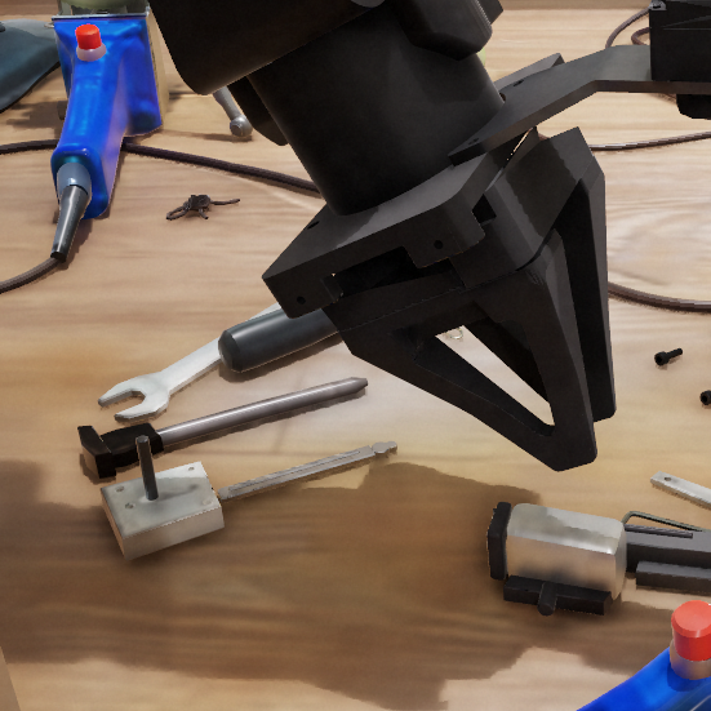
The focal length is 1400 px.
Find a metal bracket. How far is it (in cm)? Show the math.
Location: (150, 518)
Opposite edges: (138, 436), (175, 544)
Apparent size = √((175 - 138)² + (544 - 436)²) = 114 px
True size ≈ 3.8 cm
Distance from the camera = focal length · true size / apparent size = 1400 · 3.8 / 114 = 46.7 cm
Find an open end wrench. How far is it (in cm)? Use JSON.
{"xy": [186, 368], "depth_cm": 54.8}
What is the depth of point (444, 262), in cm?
37.5
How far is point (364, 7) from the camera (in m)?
0.335
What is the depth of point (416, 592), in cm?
43.9
